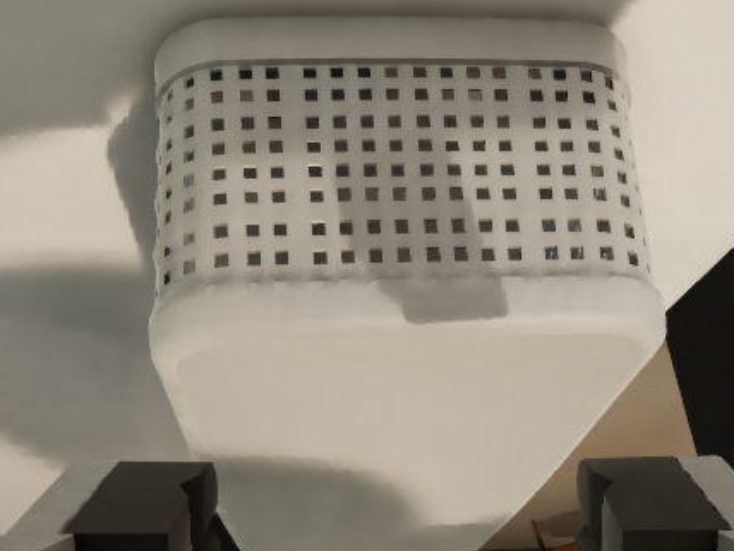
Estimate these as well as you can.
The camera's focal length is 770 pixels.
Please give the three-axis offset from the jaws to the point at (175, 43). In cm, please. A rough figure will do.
left by 4 centimetres; up by 6 centimetres; forward by 7 centimetres
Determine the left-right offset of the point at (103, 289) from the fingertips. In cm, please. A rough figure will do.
left by 9 centimetres
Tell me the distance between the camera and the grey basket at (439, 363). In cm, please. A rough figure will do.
13 centimetres
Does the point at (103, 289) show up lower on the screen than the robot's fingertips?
no
